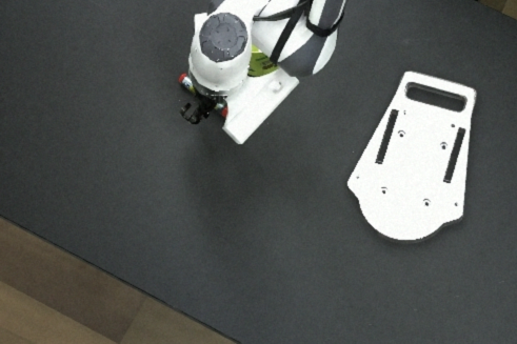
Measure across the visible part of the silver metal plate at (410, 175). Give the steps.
Physical size ≈ 16.6 cm
Edges: (363, 152), (467, 164)
Size in the image = √((467 - 363)² + (164 - 152)²) = 105 px
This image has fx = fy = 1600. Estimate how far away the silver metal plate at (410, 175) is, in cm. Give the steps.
Depth = focal length · physical size / size in the image = 1600 · 16.6 / 105 = 253.0 cm
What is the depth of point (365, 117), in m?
2.60
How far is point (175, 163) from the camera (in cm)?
257.9
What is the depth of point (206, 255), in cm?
252.2
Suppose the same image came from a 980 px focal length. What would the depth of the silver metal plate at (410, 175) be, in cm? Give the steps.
Depth = focal length · physical size / size in the image = 980 · 16.6 / 105 = 154.9 cm
